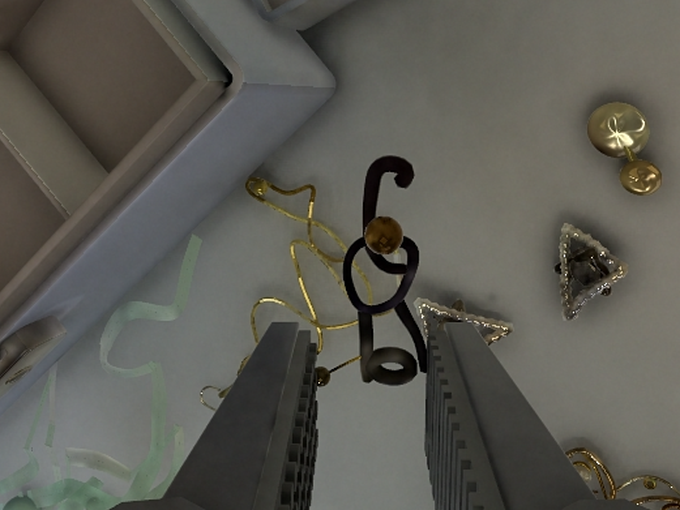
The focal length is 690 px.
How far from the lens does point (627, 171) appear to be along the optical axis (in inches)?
6.89

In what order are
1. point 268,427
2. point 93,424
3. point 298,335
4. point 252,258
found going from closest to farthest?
point 268,427
point 298,335
point 252,258
point 93,424

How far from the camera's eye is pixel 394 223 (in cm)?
10.3

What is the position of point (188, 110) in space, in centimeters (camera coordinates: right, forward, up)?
(-3.2, 14.4, 3.0)

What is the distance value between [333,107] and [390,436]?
10.3 centimetres

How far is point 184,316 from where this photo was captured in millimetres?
234

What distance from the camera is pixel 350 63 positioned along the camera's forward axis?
19.7 cm

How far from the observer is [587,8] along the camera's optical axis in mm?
174

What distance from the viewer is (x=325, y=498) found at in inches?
9.08

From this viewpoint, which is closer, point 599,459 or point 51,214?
point 599,459

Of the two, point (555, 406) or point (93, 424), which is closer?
point (555, 406)

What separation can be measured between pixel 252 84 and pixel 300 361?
2.83 inches

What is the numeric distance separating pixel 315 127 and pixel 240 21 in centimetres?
4.7

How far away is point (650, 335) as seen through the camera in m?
0.19

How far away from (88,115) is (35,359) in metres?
0.08

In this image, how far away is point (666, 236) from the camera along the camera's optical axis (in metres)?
0.18

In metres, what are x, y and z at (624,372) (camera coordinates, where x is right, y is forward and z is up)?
(0.079, 0.190, -0.033)
